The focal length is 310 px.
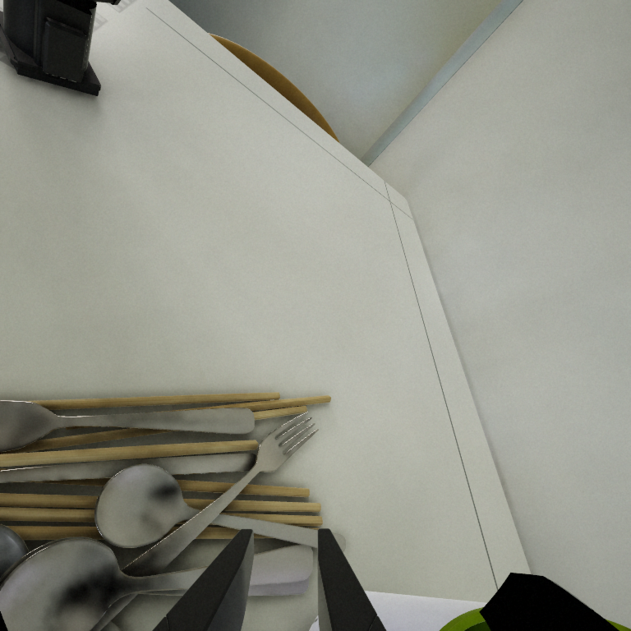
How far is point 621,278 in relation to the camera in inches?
16.10

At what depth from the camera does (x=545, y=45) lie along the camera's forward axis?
0.630 meters

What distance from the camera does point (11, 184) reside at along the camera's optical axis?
8.54 inches

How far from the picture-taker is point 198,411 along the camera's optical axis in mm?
211

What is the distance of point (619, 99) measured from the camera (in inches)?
19.05

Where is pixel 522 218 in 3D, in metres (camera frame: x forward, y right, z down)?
(0.546, 0.365, -0.171)

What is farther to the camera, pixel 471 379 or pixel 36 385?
pixel 471 379

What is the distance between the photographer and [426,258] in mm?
695

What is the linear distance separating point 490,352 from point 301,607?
1.474ft

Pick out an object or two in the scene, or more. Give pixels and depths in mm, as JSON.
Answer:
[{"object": "utensil", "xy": [255, 590], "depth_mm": 184}, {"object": "tan wooden chopstick", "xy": [122, 453], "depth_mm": 171}]

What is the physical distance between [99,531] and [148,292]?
15.6cm

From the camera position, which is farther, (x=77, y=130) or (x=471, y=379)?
(x=471, y=379)

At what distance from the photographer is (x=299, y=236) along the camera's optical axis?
1.349 feet

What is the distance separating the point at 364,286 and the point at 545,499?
1.179 ft

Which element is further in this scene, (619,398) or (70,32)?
(619,398)

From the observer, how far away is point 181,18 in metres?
0.499

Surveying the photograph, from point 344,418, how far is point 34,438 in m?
0.230

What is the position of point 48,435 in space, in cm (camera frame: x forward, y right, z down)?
(16.7, -14.4, 6.4)
